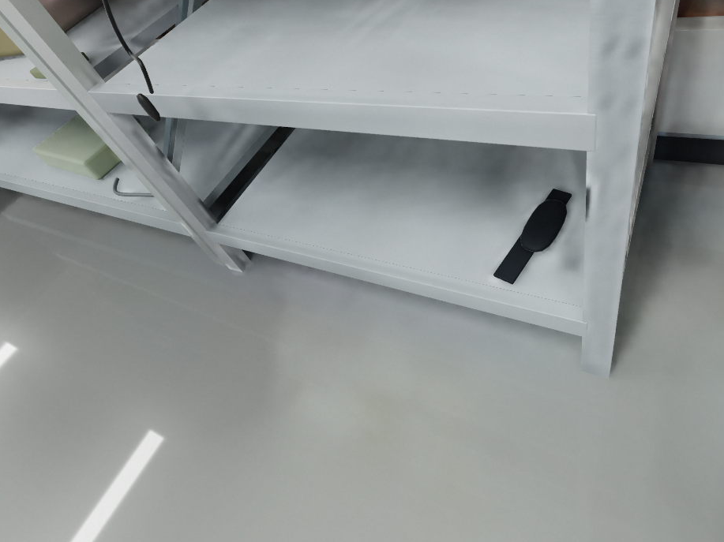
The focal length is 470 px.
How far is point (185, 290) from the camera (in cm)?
135.7
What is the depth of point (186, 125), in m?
1.628
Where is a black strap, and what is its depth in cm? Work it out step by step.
Location: (548, 225)
Edges: (523, 229), (549, 246)
Size in the image = √((549 − 523)² + (246 − 229)²) = 31 px
Physical size ≈ 5.9 cm
Depth = focal length × physical size ÷ size in the image = 470 × 5.9 ÷ 31 = 89.5 cm
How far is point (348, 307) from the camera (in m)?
1.158
